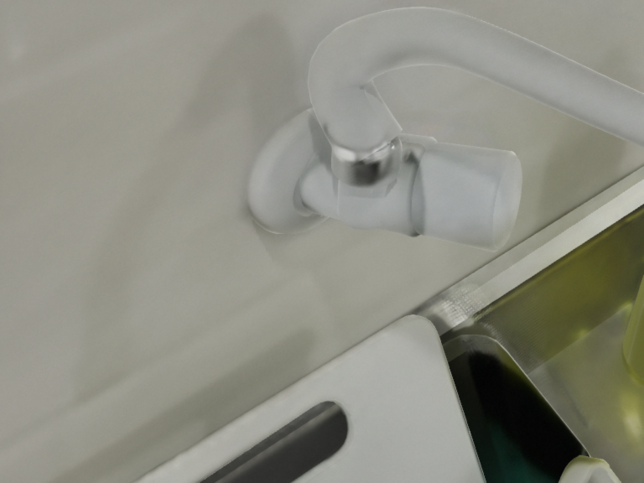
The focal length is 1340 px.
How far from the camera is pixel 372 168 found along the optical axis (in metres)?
0.504

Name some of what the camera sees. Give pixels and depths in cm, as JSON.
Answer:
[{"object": "white wall tap knob", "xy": [468, 195], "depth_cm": 50.7}, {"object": "white wall tap spout", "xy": [342, 95], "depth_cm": 49.3}, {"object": "white cutting board", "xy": [390, 374], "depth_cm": 62.4}]

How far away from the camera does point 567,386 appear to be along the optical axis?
786 millimetres

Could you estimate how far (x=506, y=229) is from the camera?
0.526 m

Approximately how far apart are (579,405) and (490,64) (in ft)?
1.240

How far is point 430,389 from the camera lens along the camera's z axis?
2.093 feet

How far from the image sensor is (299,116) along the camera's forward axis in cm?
53.1

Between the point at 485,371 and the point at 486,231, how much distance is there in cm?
19.3

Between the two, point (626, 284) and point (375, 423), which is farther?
point (626, 284)

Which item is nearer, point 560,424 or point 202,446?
point 202,446

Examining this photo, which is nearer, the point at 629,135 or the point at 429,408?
the point at 629,135

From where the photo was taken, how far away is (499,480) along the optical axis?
2.253 feet

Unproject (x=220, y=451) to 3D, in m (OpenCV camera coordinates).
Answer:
(-0.043, 0.090, 0.574)

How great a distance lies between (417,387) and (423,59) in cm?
21.4

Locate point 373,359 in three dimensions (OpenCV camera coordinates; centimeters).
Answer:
(2.4, 5.4, 61.8)

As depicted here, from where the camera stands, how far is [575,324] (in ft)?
2.625

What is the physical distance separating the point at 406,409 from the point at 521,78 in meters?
0.235

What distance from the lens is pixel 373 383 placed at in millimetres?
618
